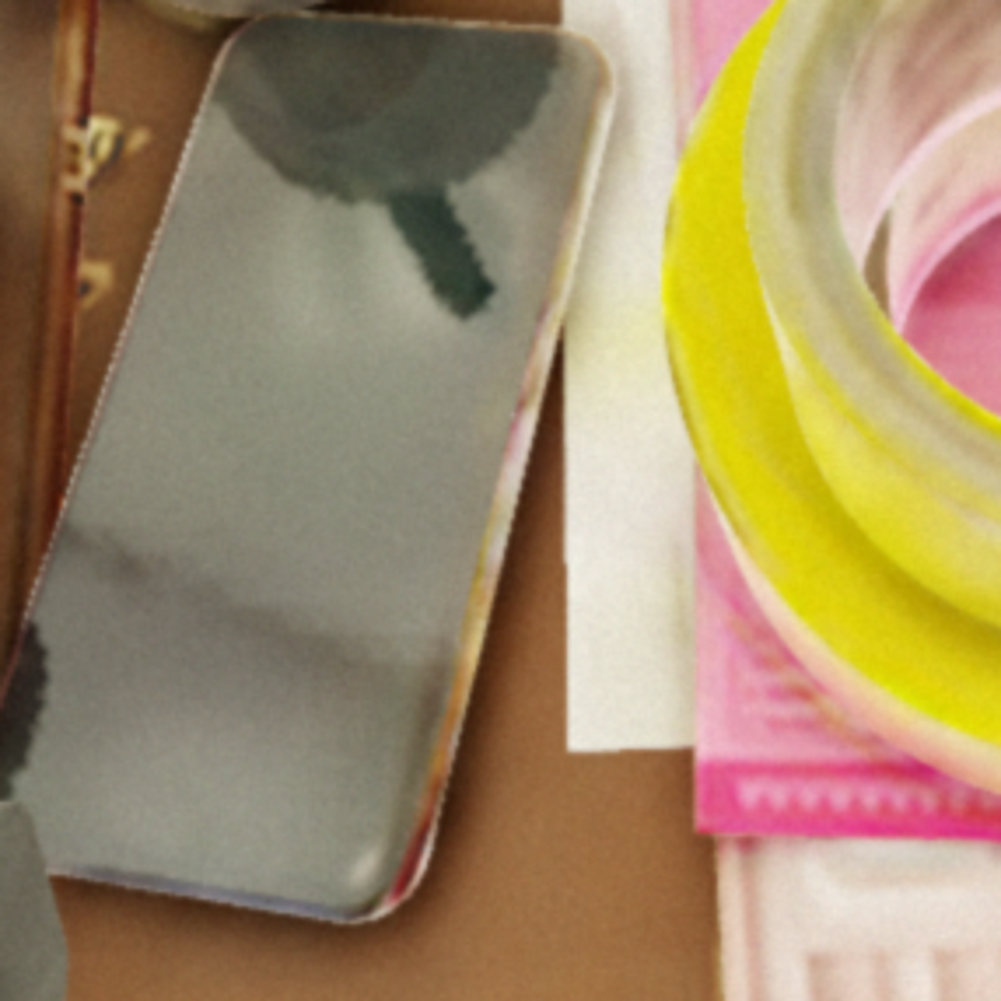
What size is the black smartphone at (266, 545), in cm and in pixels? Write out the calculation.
True size ~ 15.6 cm
Edge pixels: (179, 895), (398, 17)
Size in the image = sqrt((398 - 179)**2 + (895 - 17)**2) = 905 px
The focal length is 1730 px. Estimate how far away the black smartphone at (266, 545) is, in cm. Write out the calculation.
Distance from the camera = focal length * true size / size in the image = 1730 * 15.6 / 905 = 29.8 cm
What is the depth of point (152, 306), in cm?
30.3
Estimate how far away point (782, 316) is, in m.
0.183
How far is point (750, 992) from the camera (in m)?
0.259
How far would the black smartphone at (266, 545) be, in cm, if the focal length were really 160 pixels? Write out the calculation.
Distance from the camera = focal length * true size / size in the image = 160 * 15.6 / 905 = 2.8 cm
